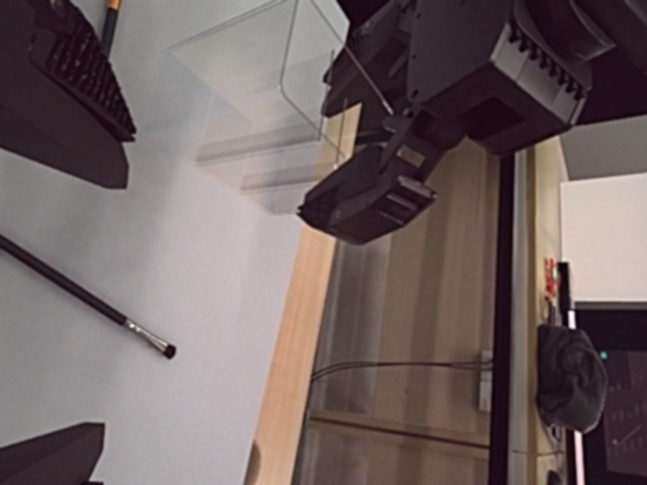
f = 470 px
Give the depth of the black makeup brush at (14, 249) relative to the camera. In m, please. 0.258 m
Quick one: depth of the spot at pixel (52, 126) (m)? 0.121 m
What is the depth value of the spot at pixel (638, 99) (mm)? 1117 mm
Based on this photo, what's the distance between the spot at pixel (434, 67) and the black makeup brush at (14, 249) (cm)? 23.6 cm
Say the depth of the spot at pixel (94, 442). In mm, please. 152 mm
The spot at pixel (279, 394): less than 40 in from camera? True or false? true
